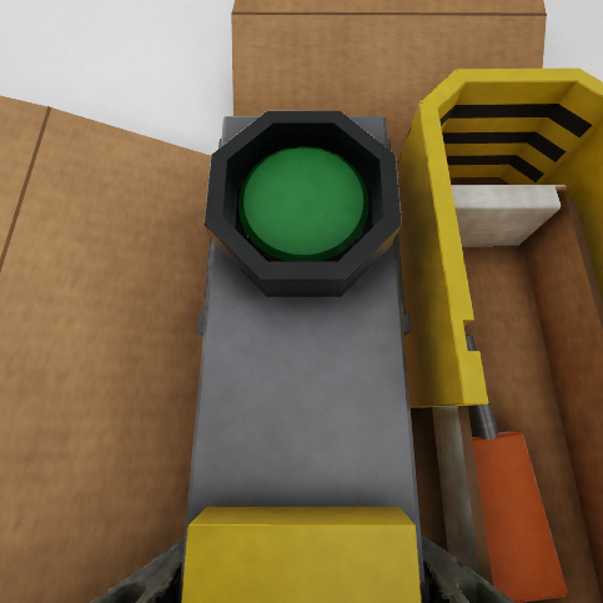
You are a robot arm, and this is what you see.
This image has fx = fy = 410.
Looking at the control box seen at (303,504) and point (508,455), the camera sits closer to the control box seen at (303,504).
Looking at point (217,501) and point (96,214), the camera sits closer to point (217,501).
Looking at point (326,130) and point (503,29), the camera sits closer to point (326,130).
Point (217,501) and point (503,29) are 0.179m apart.
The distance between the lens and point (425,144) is 0.099m.
